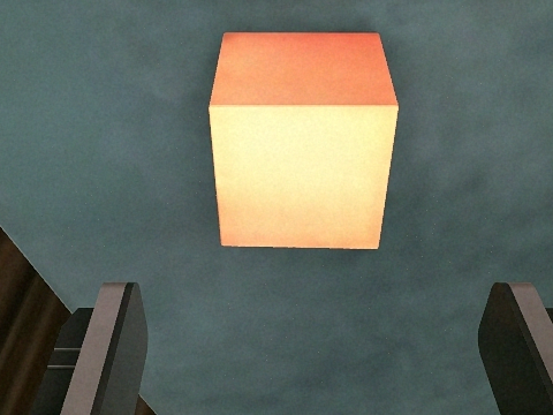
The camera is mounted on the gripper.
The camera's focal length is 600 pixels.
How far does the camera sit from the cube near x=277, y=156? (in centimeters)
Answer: 16.7 centimeters.
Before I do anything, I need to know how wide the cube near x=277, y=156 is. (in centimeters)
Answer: 5.0 centimeters.
